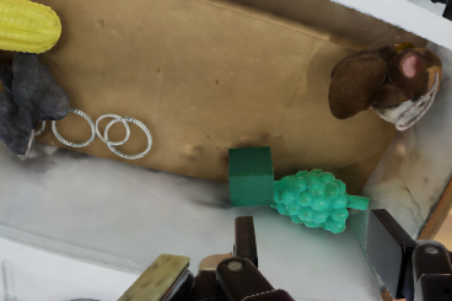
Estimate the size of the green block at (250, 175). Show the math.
Physical span ≈ 4.0 cm
Opposite edges: (249, 147), (252, 206)
Apparent span = √((252 - 249)² + (206 - 147)²) = 59 px
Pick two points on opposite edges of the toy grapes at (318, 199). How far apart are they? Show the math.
Physical span ≈ 4.0 cm
Opposite edges: (310, 227), (327, 172)
Apparent span = √((327 - 310)² + (227 - 172)²) = 58 px
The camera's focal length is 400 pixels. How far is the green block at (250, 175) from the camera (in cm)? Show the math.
Depth = focal length × physical span / apparent span = 400 × 4.0 / 59 = 27.1 cm
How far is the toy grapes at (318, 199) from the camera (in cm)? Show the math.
Depth = focal length × physical span / apparent span = 400 × 4.0 / 58 = 27.6 cm
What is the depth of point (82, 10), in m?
0.22
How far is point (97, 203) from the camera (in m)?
0.23
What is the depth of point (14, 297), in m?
0.20
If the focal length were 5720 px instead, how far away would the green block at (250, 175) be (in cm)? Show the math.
Depth = focal length × physical span / apparent span = 5720 × 4.0 / 59 = 387.8 cm
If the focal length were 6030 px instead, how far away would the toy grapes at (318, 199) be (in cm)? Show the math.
Depth = focal length × physical span / apparent span = 6030 × 4.0 / 58 = 415.9 cm
